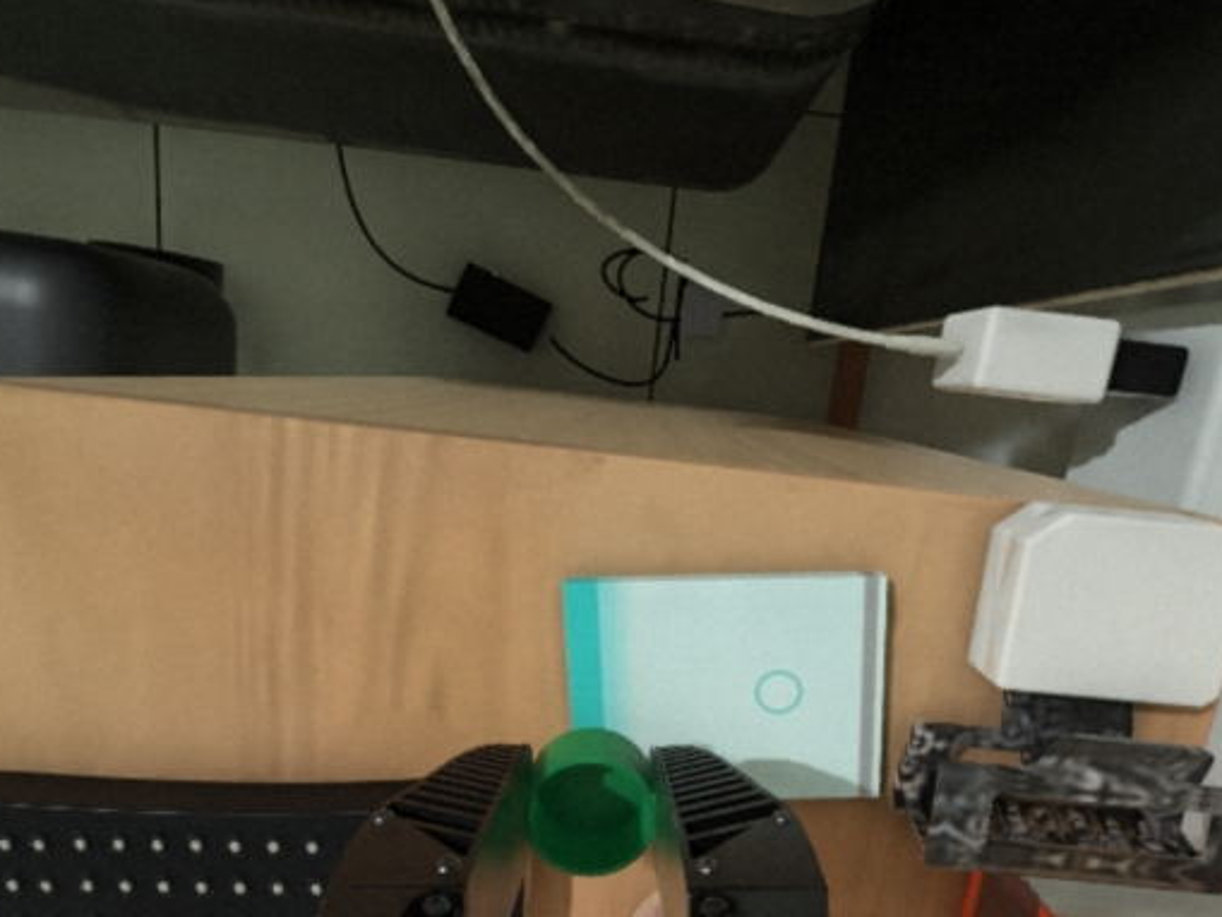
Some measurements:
Input: What's farther from the viewpoint: the small white case or the white charger at 1043,370? Format: JSON
Output: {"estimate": "white charger"}
Input: Which object, the white cable at 553,174 or the green bottle cap, has more distance to the camera? Format: JSON
Output: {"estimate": "white cable"}
Input: The black marbled hair clip — depth in millimetres? Format: JSON
Output: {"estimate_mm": 187}
Input: Does the white charger at 1043,370 measure wider than 60 mm across? Format: JSON
Output: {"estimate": false}
